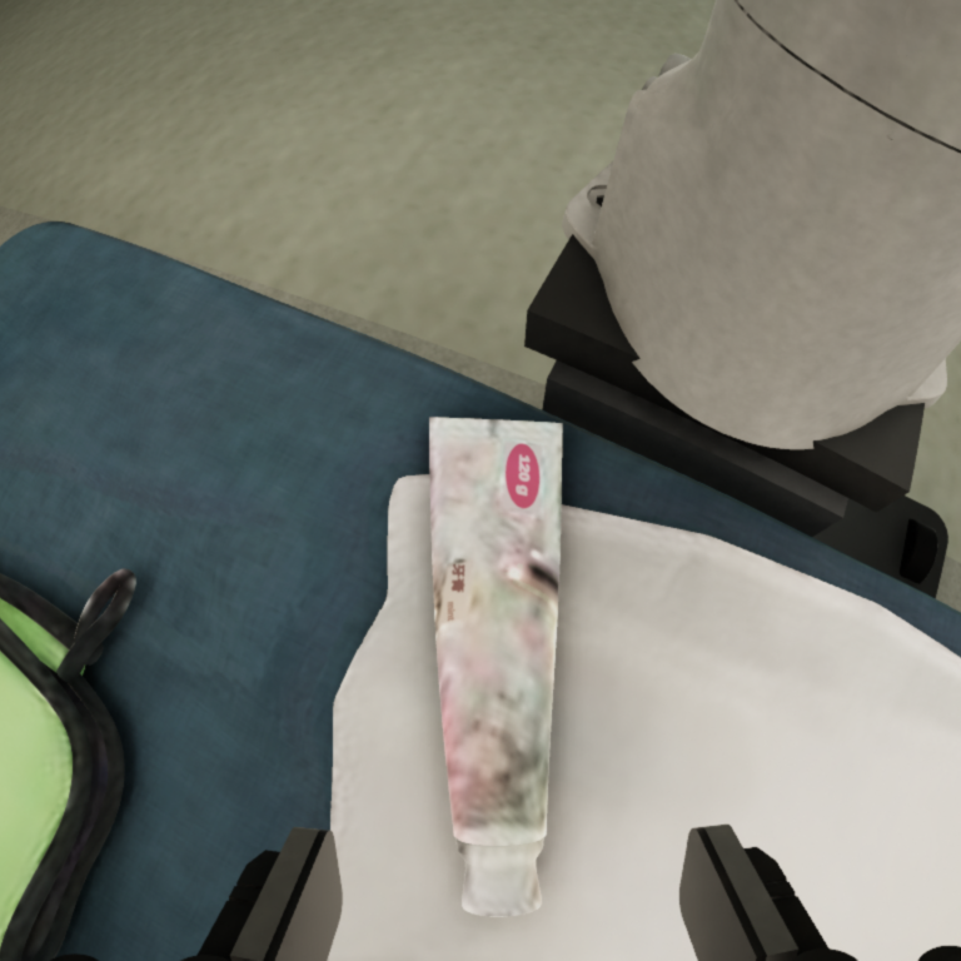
gripper tip distance to pixel [633, 407]:
19.8 cm
gripper tip distance to pixel [826, 51]:
18.4 cm
gripper tip distance to pixel [371, 695]:
12.6 cm
